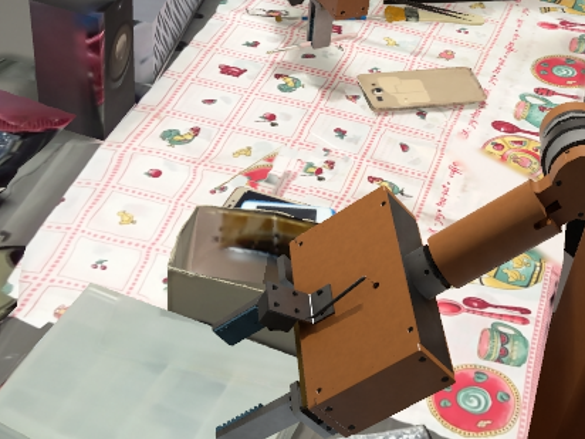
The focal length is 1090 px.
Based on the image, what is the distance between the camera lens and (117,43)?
1.241 meters

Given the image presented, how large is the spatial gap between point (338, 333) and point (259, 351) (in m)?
0.286

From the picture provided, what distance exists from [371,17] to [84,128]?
0.466m

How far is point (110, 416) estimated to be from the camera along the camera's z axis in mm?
933

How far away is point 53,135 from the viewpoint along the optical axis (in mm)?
1240

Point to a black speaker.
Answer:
[87, 29]

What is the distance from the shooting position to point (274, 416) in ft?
2.438

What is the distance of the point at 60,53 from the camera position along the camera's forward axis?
1225mm

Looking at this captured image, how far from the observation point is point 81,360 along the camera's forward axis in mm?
977

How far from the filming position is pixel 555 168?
69.0 centimetres

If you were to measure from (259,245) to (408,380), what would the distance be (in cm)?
42.8

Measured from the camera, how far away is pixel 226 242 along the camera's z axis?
1098 millimetres

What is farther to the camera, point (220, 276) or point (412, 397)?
point (220, 276)

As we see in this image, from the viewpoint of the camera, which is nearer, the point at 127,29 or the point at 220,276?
the point at 220,276

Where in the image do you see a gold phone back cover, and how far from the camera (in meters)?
[433,94], 1.397 meters

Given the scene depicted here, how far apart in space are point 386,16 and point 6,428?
856 mm

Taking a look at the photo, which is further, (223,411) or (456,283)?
(223,411)

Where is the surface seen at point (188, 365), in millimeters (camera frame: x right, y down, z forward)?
(-94, 132, 982)

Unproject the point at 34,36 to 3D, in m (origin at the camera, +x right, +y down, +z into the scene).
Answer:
(-0.291, -0.206, 1.222)
